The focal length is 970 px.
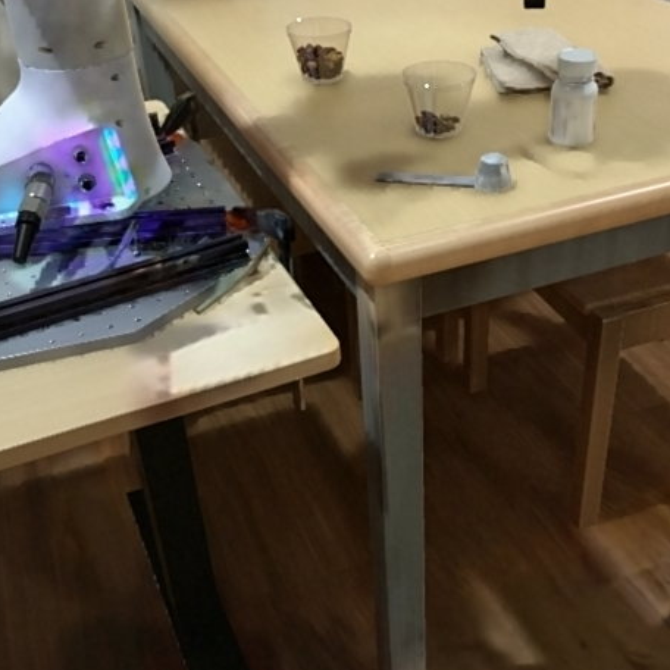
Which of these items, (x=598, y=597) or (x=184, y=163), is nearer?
(x=184, y=163)

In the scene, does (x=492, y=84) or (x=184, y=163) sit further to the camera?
(x=492, y=84)

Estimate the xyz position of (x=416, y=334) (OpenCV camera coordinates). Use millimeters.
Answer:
(85, -1, 1000)

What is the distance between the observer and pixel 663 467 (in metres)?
1.76

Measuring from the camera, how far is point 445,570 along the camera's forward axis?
158.7 cm

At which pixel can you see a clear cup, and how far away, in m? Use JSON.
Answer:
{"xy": [435, 80], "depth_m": 1.158}

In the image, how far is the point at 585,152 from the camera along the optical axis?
1075 mm

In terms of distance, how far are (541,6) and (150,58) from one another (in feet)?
3.81

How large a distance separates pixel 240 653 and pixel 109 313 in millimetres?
670

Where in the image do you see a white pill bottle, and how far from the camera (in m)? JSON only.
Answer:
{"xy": [563, 131], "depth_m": 1.079}

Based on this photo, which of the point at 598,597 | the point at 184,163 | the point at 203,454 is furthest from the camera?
the point at 203,454

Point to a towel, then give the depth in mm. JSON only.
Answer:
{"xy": [513, 75], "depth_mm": 1252}

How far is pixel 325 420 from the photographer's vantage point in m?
1.94

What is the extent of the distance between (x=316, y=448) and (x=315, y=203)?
3.010 ft

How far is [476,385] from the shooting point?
6.461 ft

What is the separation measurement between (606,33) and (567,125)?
434mm

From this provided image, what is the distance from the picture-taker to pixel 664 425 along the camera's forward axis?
6.093ft

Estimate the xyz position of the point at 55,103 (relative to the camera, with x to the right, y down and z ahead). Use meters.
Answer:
(-0.267, -0.221, 0.953)

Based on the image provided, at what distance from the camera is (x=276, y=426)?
1931 mm

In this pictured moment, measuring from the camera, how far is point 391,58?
137.5 cm
